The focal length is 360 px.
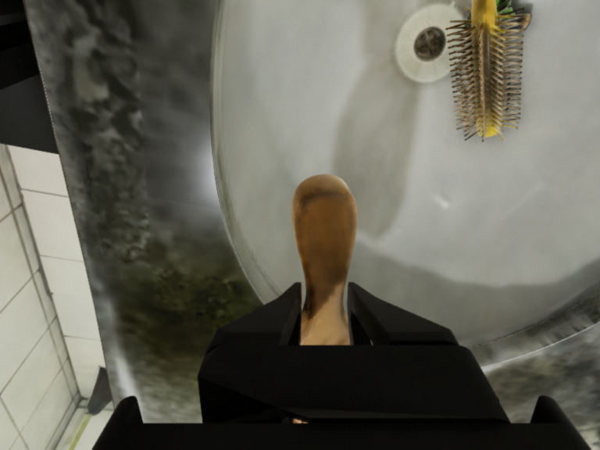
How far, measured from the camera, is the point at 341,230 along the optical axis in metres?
0.138

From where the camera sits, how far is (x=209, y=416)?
9.2cm

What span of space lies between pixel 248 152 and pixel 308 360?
0.490 ft

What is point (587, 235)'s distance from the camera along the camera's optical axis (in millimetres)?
250

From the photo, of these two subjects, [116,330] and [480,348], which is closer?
[116,330]

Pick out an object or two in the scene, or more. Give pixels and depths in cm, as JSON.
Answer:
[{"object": "yellow round brush", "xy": [487, 64], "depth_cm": 23.1}]

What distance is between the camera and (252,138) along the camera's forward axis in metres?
0.217

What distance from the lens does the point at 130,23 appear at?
0.446 ft

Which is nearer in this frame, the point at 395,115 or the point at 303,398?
the point at 303,398

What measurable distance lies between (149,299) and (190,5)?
164 millimetres

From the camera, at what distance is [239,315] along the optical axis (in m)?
0.231

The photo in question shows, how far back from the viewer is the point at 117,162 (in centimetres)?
17.0

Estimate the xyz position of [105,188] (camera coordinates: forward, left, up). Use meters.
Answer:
(0.179, 0.094, 0.018)

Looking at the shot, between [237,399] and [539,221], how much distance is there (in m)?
0.281

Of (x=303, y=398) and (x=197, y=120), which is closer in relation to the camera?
(x=303, y=398)

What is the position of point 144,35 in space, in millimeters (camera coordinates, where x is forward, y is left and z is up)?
(138, 58, 71)

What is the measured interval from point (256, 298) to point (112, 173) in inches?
4.10

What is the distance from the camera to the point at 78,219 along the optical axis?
0.190m
